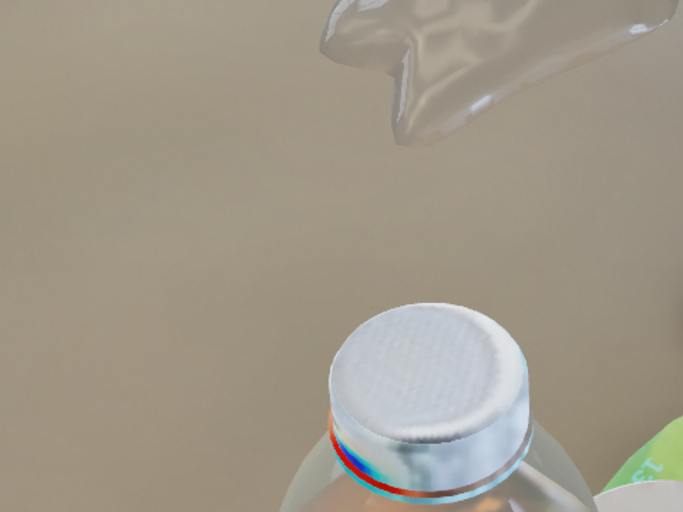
Give me the depth of the surface at <275, 165>. I need it in centimetres. 108.6 centimetres.
distance from the surface at <554, 105> to the surface at <672, 93>? I need it in centimetres. 4.9 centimetres.
What's the distance from my viewpoint to the surface at <293, 61>? I need it in centimetres. 113.0 centimetres.
What's the straight distance from the surface at <228, 342> over to the surface at <275, 165>? I need it in centimetres. 9.8 centimetres.
How far apart are the surface at <293, 61> and the surface at <256, 309> in real space, point to point? I need it in centimetres. 14.3 centimetres.
Could you estimate how far the surface at <228, 342> is from the camera? I need it in centimetres. 101.9 centimetres.
